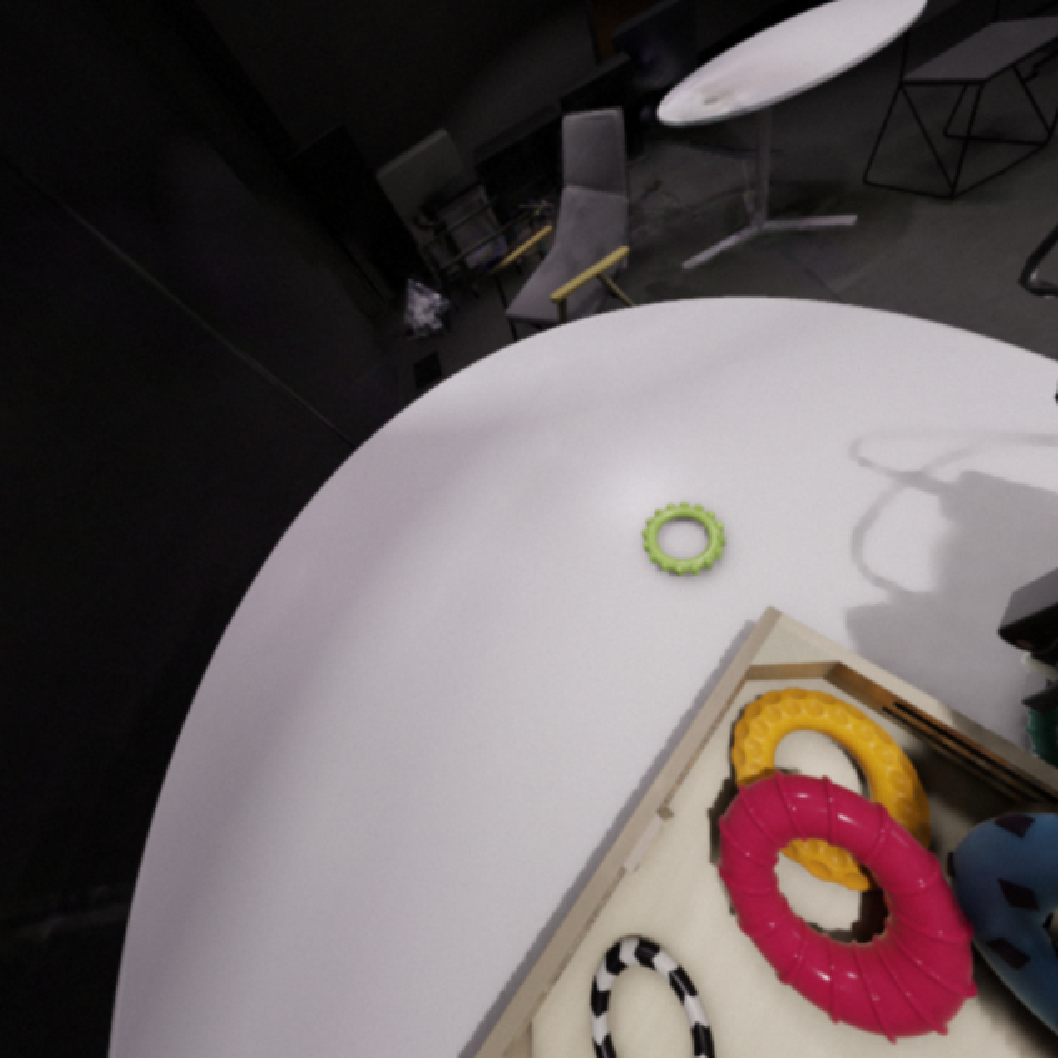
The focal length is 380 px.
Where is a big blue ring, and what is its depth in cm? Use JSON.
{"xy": [1022, 862], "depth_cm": 14.8}
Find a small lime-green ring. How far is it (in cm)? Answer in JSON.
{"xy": [652, 548], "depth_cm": 32.9}
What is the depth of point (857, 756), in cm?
21.0
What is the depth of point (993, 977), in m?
0.168
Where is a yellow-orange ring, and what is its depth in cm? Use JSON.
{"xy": [820, 712], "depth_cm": 22.1}
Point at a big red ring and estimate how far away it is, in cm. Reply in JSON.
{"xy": [909, 988], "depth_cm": 15.6}
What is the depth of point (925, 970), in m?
0.154
